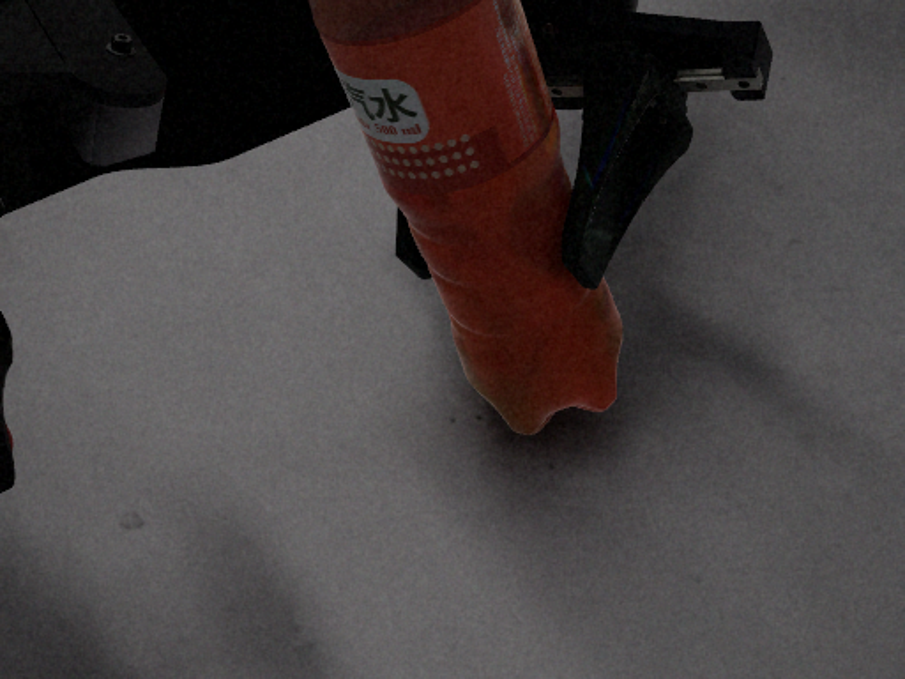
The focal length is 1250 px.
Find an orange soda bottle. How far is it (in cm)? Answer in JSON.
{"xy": [467, 209], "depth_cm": 39.8}
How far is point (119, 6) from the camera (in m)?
1.055
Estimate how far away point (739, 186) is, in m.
0.573
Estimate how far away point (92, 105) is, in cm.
31.0
